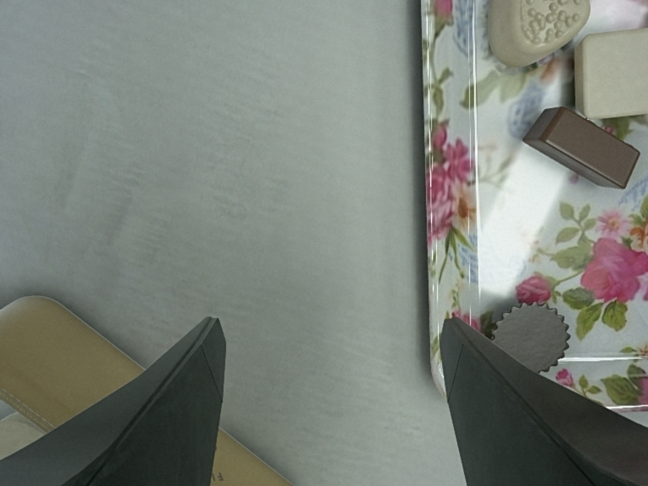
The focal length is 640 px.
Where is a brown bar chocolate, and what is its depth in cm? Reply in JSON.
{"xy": [558, 131], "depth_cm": 21.2}
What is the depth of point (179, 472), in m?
0.11
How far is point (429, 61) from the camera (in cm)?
21.6
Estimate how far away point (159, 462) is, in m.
0.10
